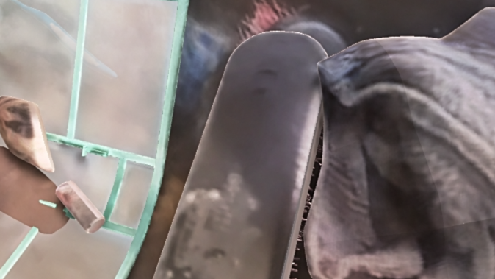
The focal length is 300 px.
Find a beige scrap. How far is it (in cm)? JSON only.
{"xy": [15, 124], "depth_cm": 21.4}
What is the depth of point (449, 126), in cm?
10.4
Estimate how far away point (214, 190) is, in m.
0.138
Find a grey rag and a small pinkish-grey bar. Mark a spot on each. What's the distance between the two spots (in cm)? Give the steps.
Grey rag: at (442, 238), depth ≈ 10.6 cm
Small pinkish-grey bar: at (92, 219), depth ≈ 19.1 cm
Difference across the image ≈ 16.3 cm
Depth difference = 19.1 − 10.6 = 8.5 cm
Total distance = √(difference across the image² + depth difference²) = √(16.3² + 8.5²) = 18.4 cm
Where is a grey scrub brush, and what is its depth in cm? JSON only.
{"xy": [255, 197], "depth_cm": 13.1}
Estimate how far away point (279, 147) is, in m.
0.136
